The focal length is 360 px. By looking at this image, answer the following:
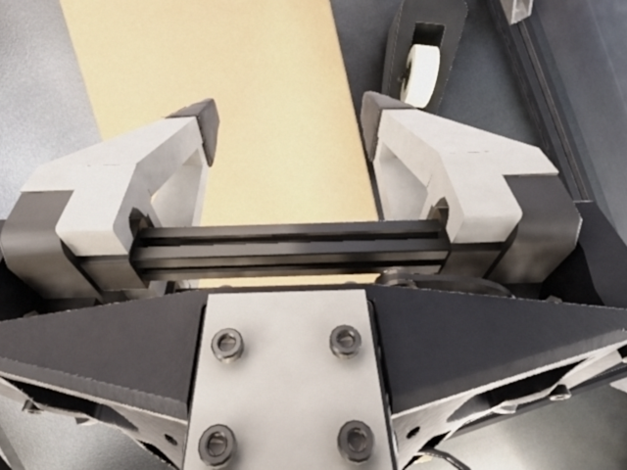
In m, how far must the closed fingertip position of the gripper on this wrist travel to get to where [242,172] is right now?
0.118

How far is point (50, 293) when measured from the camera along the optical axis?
0.087 metres

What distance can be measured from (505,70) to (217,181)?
1.020 ft

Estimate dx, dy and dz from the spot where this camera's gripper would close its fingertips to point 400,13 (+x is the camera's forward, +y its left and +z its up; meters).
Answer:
(0.160, -0.084, 0.133)

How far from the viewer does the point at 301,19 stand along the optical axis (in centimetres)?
25.0

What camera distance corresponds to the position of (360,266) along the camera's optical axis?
0.090 m

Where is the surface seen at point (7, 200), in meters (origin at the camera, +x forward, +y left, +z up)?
(0.401, 0.351, 0.040)

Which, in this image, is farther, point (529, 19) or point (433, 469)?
point (433, 469)

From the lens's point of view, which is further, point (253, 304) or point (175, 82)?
point (175, 82)

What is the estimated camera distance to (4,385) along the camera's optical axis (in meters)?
0.083

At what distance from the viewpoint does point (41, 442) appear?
17.31 inches

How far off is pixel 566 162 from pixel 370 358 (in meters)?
0.405

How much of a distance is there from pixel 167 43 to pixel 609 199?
0.436 metres

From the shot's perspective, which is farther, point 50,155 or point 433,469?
point 433,469

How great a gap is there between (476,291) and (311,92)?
0.213m

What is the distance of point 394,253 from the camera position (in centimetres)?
8.6

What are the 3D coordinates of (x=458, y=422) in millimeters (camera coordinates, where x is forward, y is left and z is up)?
(70, -27, -35)

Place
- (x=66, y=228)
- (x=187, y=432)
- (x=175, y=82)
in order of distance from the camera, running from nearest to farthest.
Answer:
1. (x=187, y=432)
2. (x=66, y=228)
3. (x=175, y=82)

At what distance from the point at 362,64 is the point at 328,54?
0.453 feet

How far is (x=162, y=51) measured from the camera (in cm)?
25.4

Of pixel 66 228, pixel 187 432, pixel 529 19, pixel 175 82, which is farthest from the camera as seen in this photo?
pixel 529 19

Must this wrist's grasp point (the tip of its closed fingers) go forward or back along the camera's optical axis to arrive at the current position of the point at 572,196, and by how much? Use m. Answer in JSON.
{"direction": "forward", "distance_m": 0.216}

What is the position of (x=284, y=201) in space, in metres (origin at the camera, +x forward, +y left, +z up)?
(0.267, 0.022, 0.025)

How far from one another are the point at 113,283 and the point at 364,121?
4.43 inches

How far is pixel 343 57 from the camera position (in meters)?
0.375

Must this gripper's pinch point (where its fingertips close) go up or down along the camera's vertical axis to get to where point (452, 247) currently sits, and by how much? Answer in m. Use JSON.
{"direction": "down", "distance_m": 0.059}

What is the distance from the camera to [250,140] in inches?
10.30
